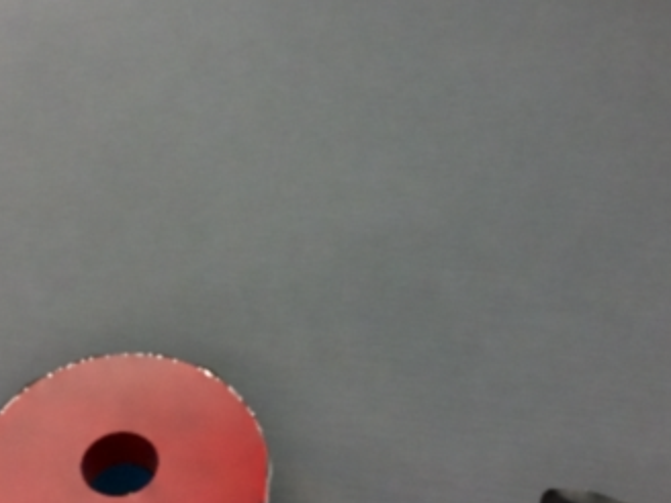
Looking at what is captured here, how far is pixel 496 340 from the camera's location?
20.3cm

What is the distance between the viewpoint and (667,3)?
0.322 m

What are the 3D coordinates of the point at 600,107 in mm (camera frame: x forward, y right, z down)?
(273, 73, -40)

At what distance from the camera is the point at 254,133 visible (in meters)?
0.254

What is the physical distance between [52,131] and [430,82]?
0.359 ft

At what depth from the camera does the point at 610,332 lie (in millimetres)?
207

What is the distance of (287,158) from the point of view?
247mm

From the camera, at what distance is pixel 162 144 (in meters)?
0.248

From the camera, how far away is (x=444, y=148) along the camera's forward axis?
0.254 metres

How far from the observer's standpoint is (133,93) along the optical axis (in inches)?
10.49

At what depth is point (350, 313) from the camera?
0.205 metres

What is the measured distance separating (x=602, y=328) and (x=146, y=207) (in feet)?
0.354

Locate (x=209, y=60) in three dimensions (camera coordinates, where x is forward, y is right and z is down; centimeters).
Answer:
(28.2, -3.8, -5.8)

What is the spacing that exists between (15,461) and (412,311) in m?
0.100

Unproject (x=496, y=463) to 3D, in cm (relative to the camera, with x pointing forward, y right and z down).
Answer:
(17.9, 2.9, 3.9)
